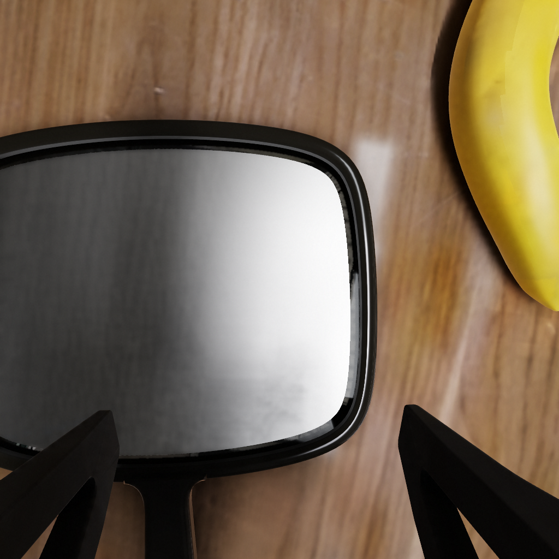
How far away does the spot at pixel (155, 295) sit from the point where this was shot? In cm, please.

18.1

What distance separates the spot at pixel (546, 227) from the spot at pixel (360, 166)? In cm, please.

7.7

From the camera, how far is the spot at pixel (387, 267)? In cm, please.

18.9

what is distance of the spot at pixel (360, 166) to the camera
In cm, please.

18.6

